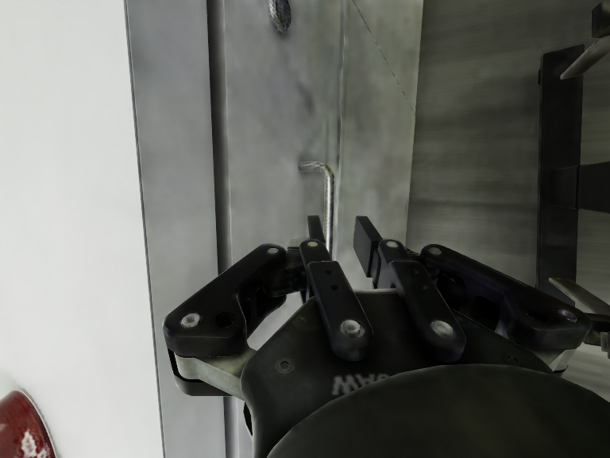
30 cm — is the spot at pixel (511,178) closer than that to the camera?
[A] No
[B] Yes
Answer:
A
depth of the spot at pixel (430,187)
[A] 47.2 cm
[B] 26.8 cm
[C] 83.3 cm
Answer:
C
Which is closest to the camera between the spot at pixel (6,29) and the spot at pixel (347,99)?
[A] the spot at pixel (347,99)
[B] the spot at pixel (6,29)
Answer:
B
Report the depth value at the spot at pixel (438,86).
[A] 121.7 cm
[B] 51.0 cm
[C] 78.8 cm
[D] 33.1 cm
Answer:
C
How distant is the spot at pixel (27,130) from the spot at pixel (438,86)?
[A] 171.7 cm
[B] 90.7 cm
[C] 25.3 cm
[D] 47.9 cm
Answer:
B
Judging by depth only, is the spot at pixel (27,130) nearer to the viewer than the spot at pixel (182,136)?
[A] Yes
[B] No
Answer:
B
